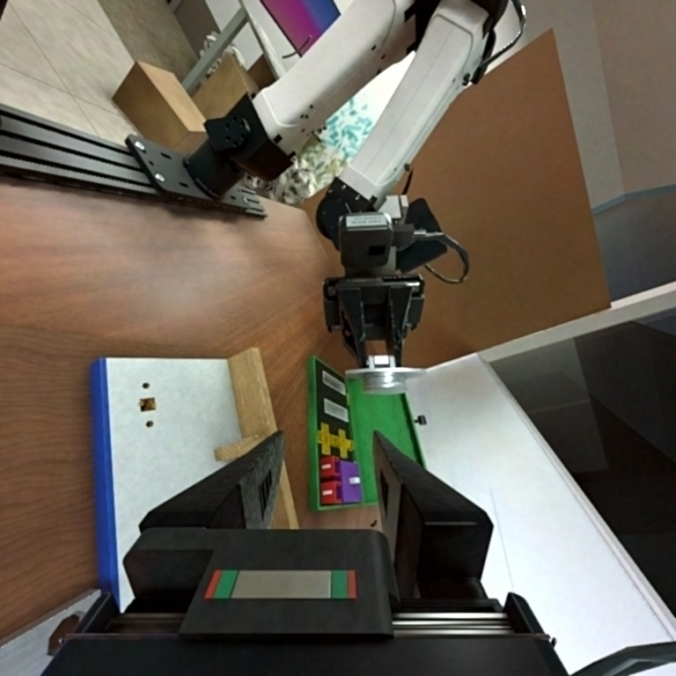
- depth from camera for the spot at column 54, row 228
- 21.2cm.
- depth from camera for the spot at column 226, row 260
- 39.9cm.
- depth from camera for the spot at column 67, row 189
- 23.2cm.
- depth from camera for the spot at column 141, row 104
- 122.4cm.
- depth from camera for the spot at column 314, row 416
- 42.7cm.
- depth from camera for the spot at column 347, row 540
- 6.2cm.
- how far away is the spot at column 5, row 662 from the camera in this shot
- 10.7cm.
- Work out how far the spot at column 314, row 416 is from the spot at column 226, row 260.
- 31.6cm.
